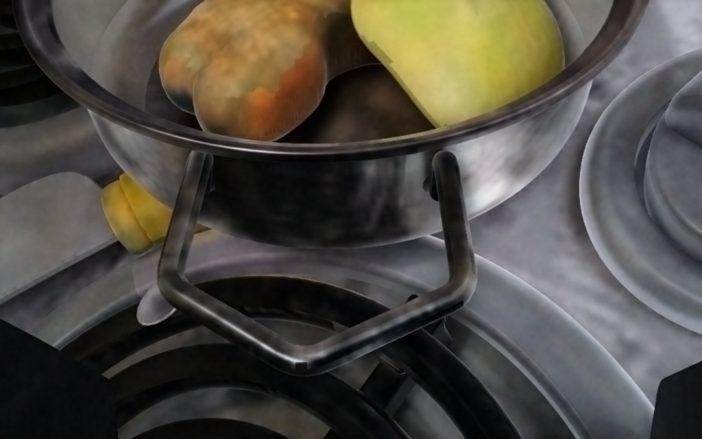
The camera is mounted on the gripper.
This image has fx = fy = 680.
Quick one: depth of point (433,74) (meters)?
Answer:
0.106 meters
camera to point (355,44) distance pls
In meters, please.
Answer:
0.123 meters
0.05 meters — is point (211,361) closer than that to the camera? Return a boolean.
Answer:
False
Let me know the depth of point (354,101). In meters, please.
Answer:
0.125 meters
